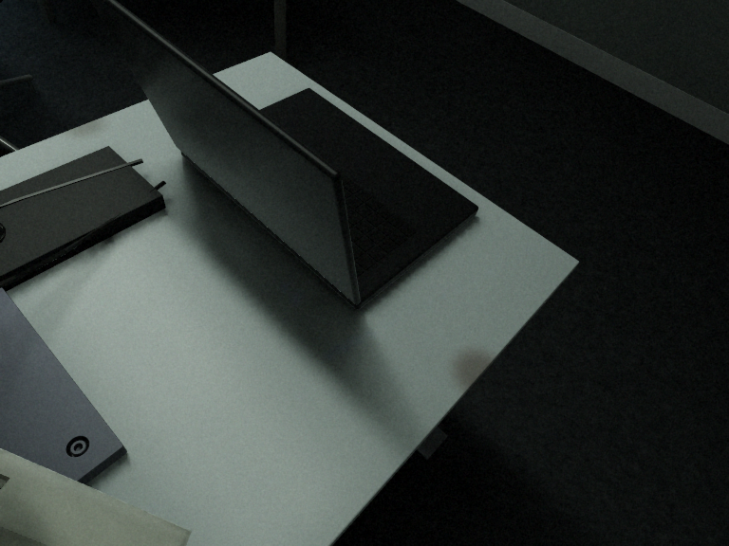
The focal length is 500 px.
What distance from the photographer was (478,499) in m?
1.140

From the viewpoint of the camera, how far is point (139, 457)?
0.432 m

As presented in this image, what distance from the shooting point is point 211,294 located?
1.774ft

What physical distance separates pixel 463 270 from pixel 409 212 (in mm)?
100

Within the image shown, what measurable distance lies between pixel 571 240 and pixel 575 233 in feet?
0.134

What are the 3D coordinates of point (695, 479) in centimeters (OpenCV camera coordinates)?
(81.9, 51.1, 123.1)

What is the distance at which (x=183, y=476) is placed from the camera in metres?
0.428

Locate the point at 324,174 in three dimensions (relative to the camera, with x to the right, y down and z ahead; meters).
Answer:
(-0.028, -0.067, 0.342)

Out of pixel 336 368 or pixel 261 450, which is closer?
pixel 261 450

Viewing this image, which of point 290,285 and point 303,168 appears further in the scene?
point 290,285

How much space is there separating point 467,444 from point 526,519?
0.665ft

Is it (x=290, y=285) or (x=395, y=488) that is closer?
(x=290, y=285)

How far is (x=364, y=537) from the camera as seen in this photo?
106.2 centimetres

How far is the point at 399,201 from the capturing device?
639mm

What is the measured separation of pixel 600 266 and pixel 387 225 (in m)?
1.282

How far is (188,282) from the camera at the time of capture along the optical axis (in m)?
0.546

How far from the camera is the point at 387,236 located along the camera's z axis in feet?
1.968
